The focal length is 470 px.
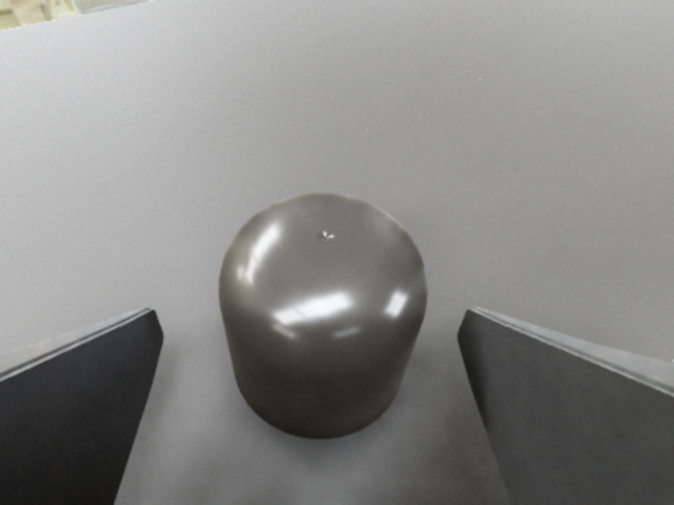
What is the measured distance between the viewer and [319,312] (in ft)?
0.31

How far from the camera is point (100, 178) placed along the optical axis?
190mm

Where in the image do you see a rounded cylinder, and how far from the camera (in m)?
(346, 306), 0.096 m

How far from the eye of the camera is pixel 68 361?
70 millimetres

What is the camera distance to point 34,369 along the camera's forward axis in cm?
6.1

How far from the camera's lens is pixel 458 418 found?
0.13 metres

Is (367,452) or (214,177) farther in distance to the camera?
(214,177)

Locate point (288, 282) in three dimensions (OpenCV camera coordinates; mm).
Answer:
(-10, 6, 97)

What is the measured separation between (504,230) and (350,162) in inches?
2.73

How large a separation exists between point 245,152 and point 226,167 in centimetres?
1.3

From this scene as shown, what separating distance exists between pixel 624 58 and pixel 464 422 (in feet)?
0.82

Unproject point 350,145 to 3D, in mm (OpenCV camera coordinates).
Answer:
(6, -49, 214)

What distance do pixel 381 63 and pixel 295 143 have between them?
0.285 feet

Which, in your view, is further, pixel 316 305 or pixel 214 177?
pixel 214 177

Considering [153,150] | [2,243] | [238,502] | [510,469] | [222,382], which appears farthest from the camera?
[153,150]

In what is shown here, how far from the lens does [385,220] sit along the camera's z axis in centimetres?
11.2

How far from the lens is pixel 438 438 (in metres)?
0.13

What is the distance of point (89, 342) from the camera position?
7.6 centimetres
